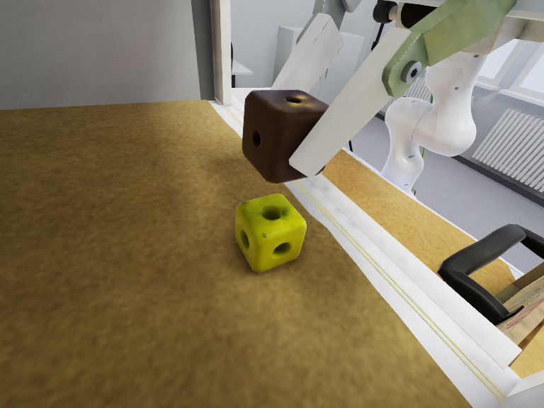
(1) How far back from the lens is the dark brown block seen at (273, 112)?
Solution: About 10.4 cm.
(2) What's the distance from my viewpoint to the yellow block seen at (280, 223)?
Solution: About 15.0 cm.
(3) Would the spot at (122, 130) be more than 10 cm from the camera in this shot? Return a boolean.
Solution: True
